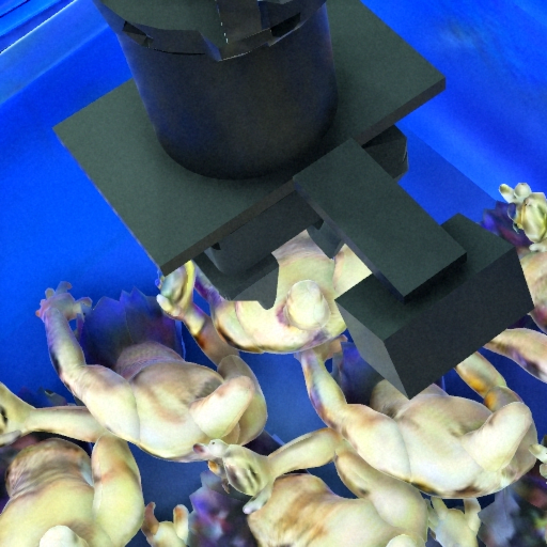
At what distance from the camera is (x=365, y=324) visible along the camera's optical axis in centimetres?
26.4

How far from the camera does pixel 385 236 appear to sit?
27.0 cm

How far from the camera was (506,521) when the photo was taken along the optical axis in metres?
0.423

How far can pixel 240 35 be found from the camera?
9.33 inches

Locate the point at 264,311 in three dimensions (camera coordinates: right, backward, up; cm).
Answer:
(-0.4, -44.6, -1.6)

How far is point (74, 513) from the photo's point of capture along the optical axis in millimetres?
408

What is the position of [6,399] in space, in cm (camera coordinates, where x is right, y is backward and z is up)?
(-10.6, -41.7, -5.0)

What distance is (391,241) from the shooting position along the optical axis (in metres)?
0.269

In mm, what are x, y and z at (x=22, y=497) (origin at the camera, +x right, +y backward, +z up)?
(-99, -416, -88)

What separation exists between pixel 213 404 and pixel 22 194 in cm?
13.8

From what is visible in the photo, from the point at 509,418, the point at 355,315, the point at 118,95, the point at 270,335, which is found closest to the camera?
the point at 355,315

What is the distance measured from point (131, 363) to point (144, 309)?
0.035 metres

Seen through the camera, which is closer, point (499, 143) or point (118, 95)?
point (118, 95)

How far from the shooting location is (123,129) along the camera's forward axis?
1.050 ft

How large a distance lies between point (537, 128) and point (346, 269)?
0.369 ft

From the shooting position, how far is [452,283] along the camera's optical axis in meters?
0.263

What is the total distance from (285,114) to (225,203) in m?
0.032

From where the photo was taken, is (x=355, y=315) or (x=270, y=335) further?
(x=270, y=335)

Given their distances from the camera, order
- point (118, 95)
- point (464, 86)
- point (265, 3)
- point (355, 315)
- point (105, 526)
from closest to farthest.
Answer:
point (265, 3)
point (355, 315)
point (118, 95)
point (105, 526)
point (464, 86)

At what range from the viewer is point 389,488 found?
1.328 feet

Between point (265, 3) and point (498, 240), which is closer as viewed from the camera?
point (265, 3)

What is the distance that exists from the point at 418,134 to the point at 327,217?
0.955ft

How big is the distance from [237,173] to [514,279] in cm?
8.4
